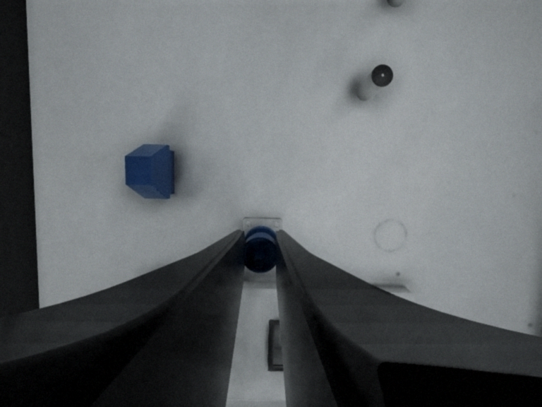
From where the picture was taken, the point at [229, 171] is about 122 millimeters away.
The point at [224, 181] lies at a distance from the point at [202, 3] of about 74 millimeters.
The camera sees the point at [175, 18] at a depth of 117 millimeters.
The point at [224, 181] is at a depth of 122 millimeters.
The real-world distance between the point at [229, 171] and the point at [175, 18] is approximately 67 millimeters.
The point at [396, 247] is at a depth of 125 millimeters.
